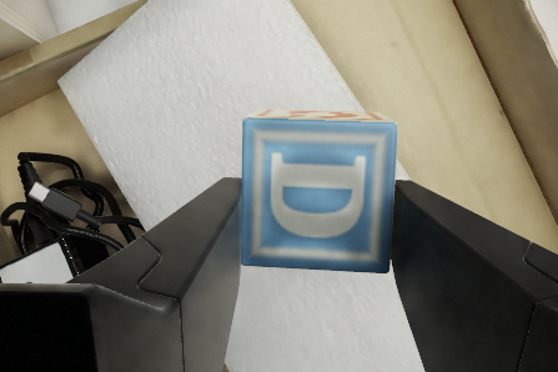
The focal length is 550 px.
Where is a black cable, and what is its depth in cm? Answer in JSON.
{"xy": [44, 196], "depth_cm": 24.9}
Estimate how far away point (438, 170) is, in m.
0.23
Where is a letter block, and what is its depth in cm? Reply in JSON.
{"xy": [298, 212], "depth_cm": 10.4}
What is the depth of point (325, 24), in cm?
23.8
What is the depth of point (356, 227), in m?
0.10
